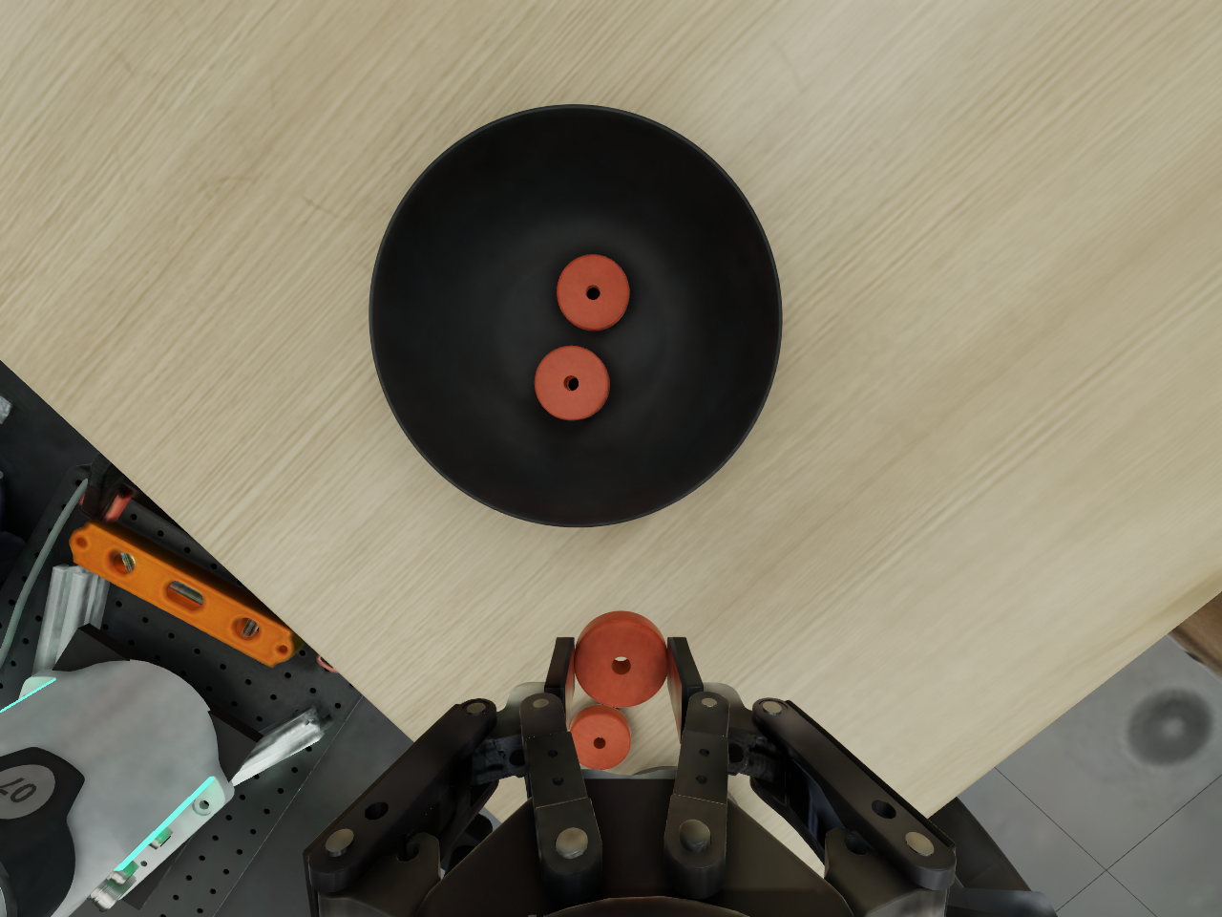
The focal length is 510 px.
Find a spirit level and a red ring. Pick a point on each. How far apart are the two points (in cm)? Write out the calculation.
Spirit level: at (106, 550), depth ≈ 41.8 cm
Red ring: at (640, 682), depth ≈ 19.9 cm
Difference across the image ≈ 42.2 cm
Depth difference = 41.8 − 19.9 = 21.9 cm
Straight-line distance = √(difference across the image² + depth difference²) = √(42.2² + 21.9²) = 47.5 cm
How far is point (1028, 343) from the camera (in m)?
0.28
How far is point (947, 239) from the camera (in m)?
0.27
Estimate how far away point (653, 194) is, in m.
0.24
